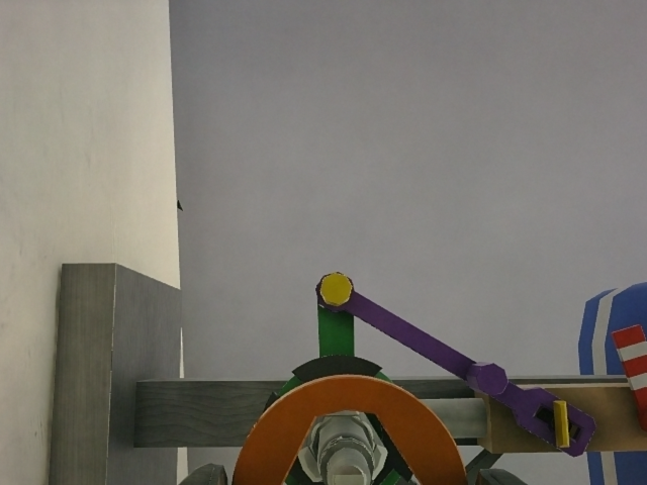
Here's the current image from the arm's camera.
If the hand keeps moving straight where it points, how far until the fingertips are level with the pin at [340, 286] in inches? No need to be exact.
5 in

If we only count the gripper's forward direction, how far is the rod at [376, 315] from the fingertips in inches? No need to be exact.
6 in

Should the hand be moved left or right to match up with the rod at [376, 315]?
Right

